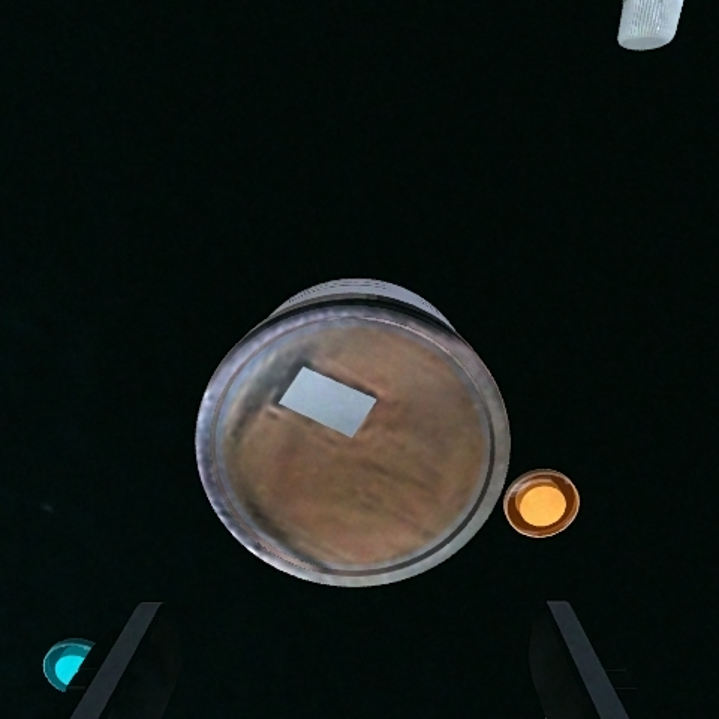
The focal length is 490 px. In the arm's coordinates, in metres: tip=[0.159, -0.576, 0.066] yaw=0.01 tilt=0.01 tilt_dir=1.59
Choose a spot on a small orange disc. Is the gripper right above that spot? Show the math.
Small orange disc: pixel (531, 496)
Spot straight below the gripper: (357, 559)
Error right in the image ~ 0.067 m
Error up in the image ~ -0.010 m (measured parallel to the ground, though from here the point appears above the landing spot)
Image right, in the arm's axes = (cos(yaw), sin(yaw)) = (cos(0.01), sin(0.01)) = (1.000, 0.010)
Image up, in the arm's axes = (-sin(yaw), cos(yaw)) = (-0.010, 1.000)
Move = error right * image right + error up * image up = 0.067 * (1.000, 0.010) + (-0.010) * (-0.010, 1.000) = (0.067, -0.009) m
New position = tip + move = (0.159, -0.576) + (0.067, -0.009) = (0.226, -0.585) m
Length of the move = sqrt(0.067**2 + (-0.009)**2) = 0.068 m
Lined up (within 0.02 m)? 0.068 >= 0.02, so no
